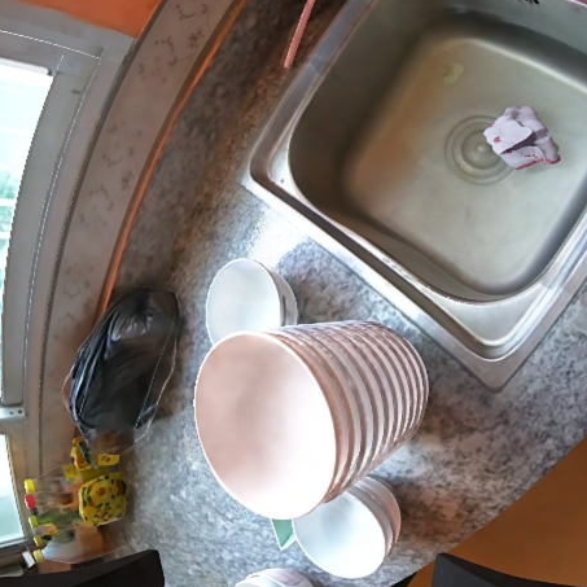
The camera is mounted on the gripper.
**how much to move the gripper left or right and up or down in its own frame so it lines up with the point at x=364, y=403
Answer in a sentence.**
In the gripper's frame, pointing the fingers straight at the point at x=364, y=403 calls for a shift of 35 mm right and 31 mm up.

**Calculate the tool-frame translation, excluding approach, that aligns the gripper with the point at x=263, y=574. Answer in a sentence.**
To center the point at x=263, y=574 on the tool axis, the gripper moves 54 mm left and 248 mm down.

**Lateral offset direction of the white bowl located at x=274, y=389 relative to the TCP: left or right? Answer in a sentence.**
To grasp the white bowl located at x=274, y=389, the jaws have to slide left.

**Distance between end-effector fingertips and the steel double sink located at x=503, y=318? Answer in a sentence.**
The distance separating the steel double sink located at x=503, y=318 from the fingertips is 296 mm.

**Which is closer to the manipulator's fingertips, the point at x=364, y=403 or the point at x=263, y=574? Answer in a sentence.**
The jaws are nearer to one of the point at x=364, y=403 and the point at x=263, y=574, namely the point at x=364, y=403.

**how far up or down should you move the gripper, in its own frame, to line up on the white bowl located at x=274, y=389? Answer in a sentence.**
The TCP, moving up or down in the tool frame to center on the white bowl located at x=274, y=389, needs to go 28 mm up.

